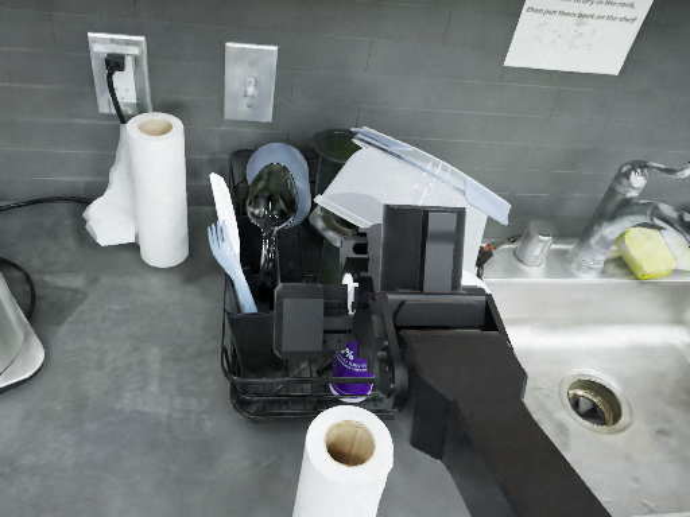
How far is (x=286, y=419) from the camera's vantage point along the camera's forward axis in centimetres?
65.2

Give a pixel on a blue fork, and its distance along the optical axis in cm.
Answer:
(229, 256), 64.6 cm

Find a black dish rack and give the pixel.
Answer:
[301,381]

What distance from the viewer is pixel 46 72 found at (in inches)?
30.14

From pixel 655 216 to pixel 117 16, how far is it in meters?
0.722

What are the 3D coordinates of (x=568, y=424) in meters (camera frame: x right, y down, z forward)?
(0.333, 0.248, 0.903)

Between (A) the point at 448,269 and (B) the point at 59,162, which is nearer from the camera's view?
(A) the point at 448,269

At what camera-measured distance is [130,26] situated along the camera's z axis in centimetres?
74.1

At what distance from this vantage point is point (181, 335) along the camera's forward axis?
29.69 inches

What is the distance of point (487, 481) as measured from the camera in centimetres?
25.6

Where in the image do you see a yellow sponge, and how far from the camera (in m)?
(632, 248), 0.980 m

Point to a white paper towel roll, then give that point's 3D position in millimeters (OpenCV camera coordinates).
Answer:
(161,229), at (-240, -38, 789)

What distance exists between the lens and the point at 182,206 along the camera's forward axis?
789 millimetres

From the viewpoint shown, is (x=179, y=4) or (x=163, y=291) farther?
(x=163, y=291)

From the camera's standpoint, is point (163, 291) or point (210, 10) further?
point (163, 291)

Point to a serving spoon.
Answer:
(270, 203)

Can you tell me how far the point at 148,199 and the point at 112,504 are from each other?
1.164ft

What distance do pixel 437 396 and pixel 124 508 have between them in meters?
0.424

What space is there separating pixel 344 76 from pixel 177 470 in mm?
537

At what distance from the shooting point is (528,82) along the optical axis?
870 millimetres

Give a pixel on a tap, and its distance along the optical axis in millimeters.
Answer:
(634, 171), 843 millimeters

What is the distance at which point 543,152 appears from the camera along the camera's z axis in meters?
0.961

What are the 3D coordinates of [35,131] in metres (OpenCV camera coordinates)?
(-0.419, -0.172, 0.819)
